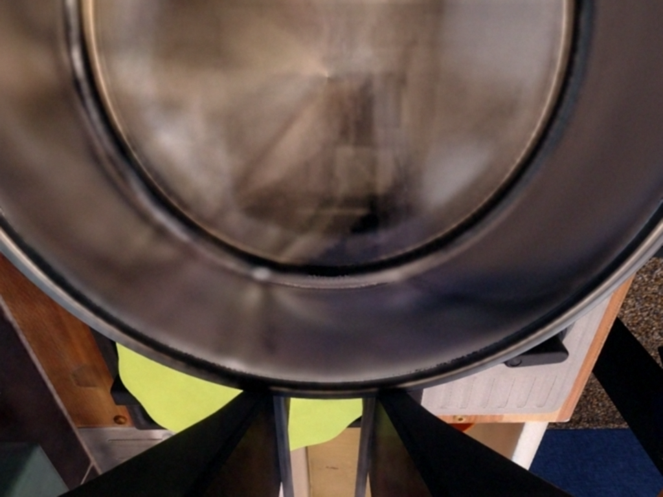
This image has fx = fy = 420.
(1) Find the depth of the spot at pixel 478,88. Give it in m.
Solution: Looks like 0.073 m.
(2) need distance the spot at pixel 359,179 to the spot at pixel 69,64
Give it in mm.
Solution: roughly 53 mm
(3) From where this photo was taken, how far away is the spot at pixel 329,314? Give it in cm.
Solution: About 8.6 cm.
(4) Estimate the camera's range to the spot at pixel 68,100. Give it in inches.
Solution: About 2.7 in.
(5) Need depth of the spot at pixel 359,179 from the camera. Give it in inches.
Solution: About 3.3 in from the camera.
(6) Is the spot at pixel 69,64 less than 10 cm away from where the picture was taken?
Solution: yes
